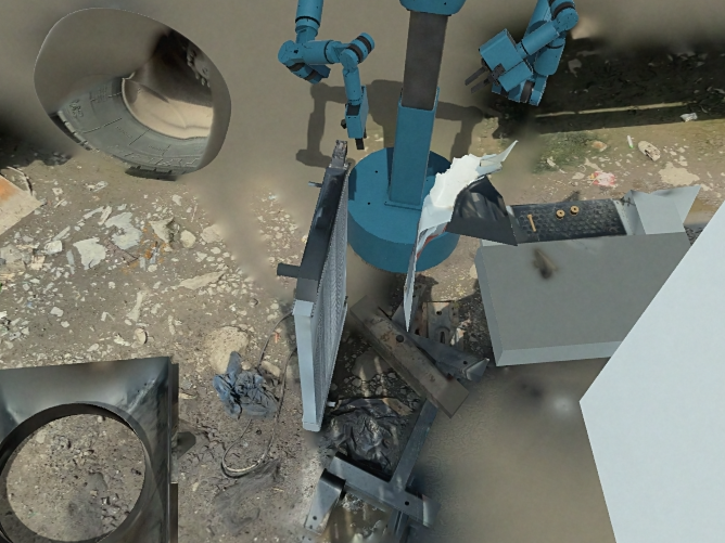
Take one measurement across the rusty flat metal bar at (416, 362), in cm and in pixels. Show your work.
True size ≈ 64.2 cm
Edge pixels: (356, 302), (460, 406)
Size in pixels = sqrt((460 - 356)^2 + (406 - 302)^2) = 147 px
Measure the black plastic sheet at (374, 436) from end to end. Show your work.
True size ≈ 33.0 cm
Edge pixels: (331, 416), (402, 449)
Size in pixels = sqrt((402 - 331)^2 + (449 - 416)^2) = 78 px
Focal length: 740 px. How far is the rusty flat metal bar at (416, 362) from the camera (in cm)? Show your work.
Distance = focal length * true size / size in pixels = 740 * 64.2 / 147 = 323.2 cm
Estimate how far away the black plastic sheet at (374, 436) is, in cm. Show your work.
Distance = focal length * true size / size in pixels = 740 * 33.0 / 78 = 313.1 cm
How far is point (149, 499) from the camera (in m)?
2.870
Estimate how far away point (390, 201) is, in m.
3.275
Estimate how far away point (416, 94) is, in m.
2.730
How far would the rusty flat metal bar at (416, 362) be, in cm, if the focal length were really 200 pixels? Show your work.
Distance = focal length * true size / size in pixels = 200 * 64.2 / 147 = 87.3 cm
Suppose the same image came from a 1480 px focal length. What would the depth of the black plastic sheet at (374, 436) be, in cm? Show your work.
Distance = focal length * true size / size in pixels = 1480 * 33.0 / 78 = 626.2 cm
